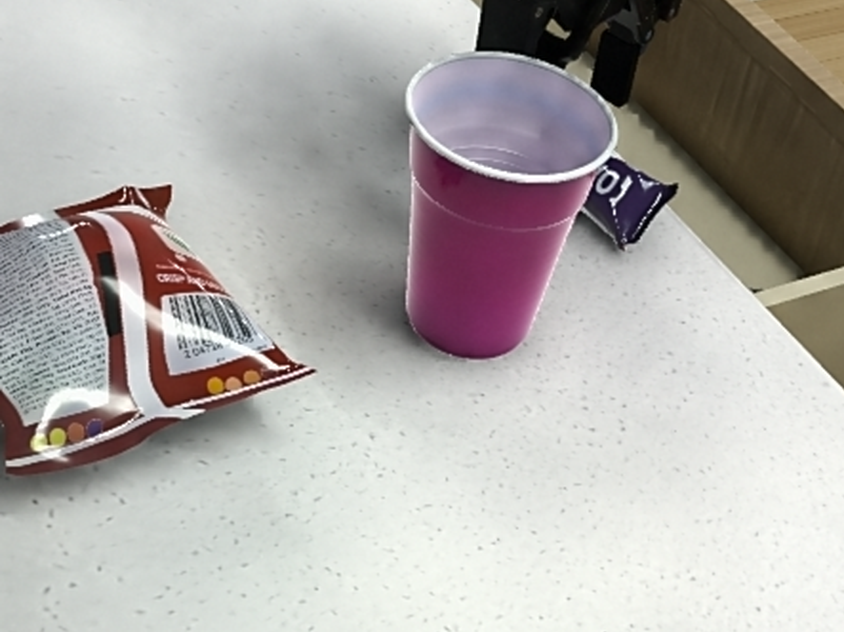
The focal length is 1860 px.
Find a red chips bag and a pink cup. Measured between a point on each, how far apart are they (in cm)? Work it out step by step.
Red chips bag: at (73, 316), depth ≈ 74.8 cm
Pink cup: at (528, 138), depth ≈ 84.5 cm
Gap in the image plane ≈ 19.8 cm
Depth gap = 84.5 − 74.8 = 9.7 cm
Total distance = √(gap in the image plane² + depth gap²) = √(19.8² + 9.7²) = 22.0 cm
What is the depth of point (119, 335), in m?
0.753
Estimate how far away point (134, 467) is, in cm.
76.2
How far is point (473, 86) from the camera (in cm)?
83.0
